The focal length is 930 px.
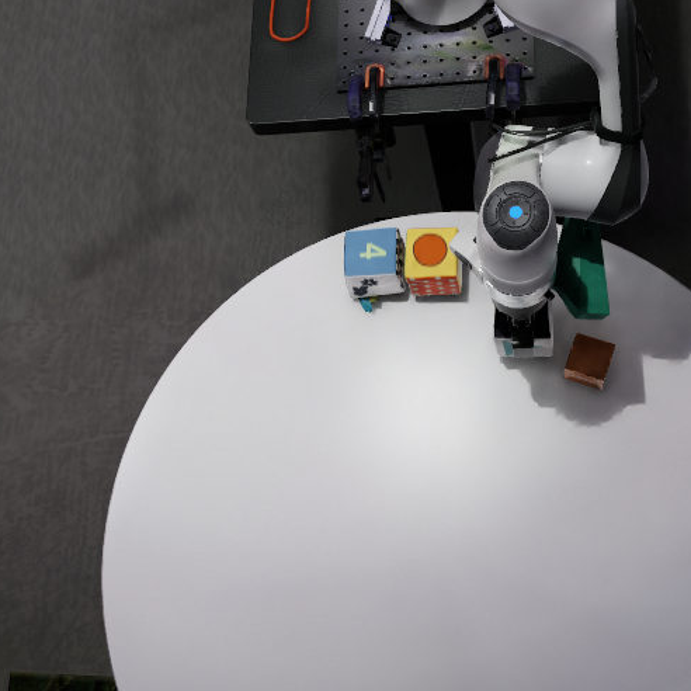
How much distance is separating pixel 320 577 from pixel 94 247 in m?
1.372

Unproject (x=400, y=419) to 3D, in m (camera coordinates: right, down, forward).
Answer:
(0.080, 0.106, 1.331)

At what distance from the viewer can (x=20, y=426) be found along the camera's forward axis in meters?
2.285

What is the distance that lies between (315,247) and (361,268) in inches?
5.53

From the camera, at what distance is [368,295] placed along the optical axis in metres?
1.385

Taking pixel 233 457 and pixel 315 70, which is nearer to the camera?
pixel 233 457

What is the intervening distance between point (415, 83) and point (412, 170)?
2.733 ft

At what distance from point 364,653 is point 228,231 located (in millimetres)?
1312

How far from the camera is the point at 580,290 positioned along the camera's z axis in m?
1.086

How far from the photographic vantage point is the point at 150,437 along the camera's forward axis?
139.8 centimetres

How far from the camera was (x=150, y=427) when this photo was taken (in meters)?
1.402

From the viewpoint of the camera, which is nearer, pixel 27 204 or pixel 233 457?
pixel 233 457

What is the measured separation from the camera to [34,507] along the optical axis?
2219 mm

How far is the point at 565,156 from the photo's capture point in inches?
38.83

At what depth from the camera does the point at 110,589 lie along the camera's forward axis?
52.83 inches

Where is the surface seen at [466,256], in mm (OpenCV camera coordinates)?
(144, -106, 1099)

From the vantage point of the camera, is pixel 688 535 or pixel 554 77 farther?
pixel 554 77
